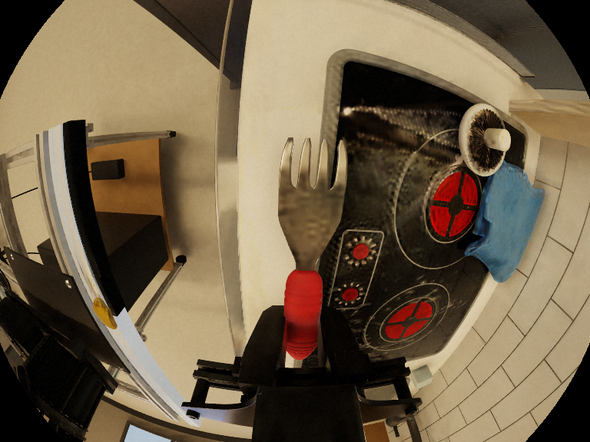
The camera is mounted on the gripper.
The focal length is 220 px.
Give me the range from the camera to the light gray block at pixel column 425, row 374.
about 0.207 m

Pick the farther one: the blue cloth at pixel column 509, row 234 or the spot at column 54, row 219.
the blue cloth at pixel column 509, row 234

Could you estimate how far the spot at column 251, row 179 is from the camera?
about 0.124 m

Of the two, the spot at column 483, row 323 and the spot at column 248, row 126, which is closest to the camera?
the spot at column 248, row 126

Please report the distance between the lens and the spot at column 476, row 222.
about 0.129 m

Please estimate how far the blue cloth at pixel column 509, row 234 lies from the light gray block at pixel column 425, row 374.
about 0.207 m

